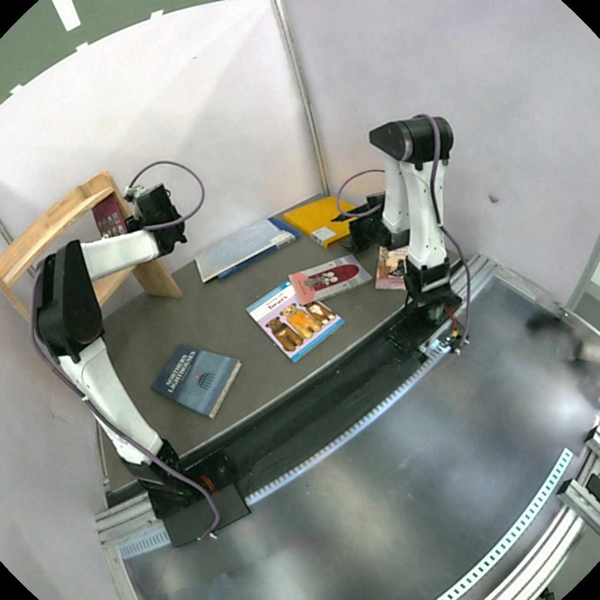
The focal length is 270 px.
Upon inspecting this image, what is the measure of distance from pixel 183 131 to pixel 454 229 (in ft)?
3.087

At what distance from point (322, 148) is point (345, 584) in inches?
52.43

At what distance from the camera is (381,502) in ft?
1.128

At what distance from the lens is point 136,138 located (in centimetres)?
67.6

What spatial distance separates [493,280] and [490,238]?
0.404 feet

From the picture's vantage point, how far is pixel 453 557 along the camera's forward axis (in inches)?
9.39

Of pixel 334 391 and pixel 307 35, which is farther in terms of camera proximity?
pixel 307 35

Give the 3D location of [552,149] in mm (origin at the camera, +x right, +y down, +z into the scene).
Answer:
(523, -312, 330)

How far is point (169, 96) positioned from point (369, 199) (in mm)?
740

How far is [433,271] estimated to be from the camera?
46.1 cm

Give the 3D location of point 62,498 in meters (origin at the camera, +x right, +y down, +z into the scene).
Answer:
(-0.522, 0.437, 0.320)

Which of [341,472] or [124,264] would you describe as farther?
[341,472]

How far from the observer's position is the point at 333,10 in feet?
1.620

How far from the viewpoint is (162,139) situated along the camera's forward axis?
731 mm

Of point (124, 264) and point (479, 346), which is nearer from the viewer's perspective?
point (124, 264)

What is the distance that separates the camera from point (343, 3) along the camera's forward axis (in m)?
0.453

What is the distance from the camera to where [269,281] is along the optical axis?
800 mm
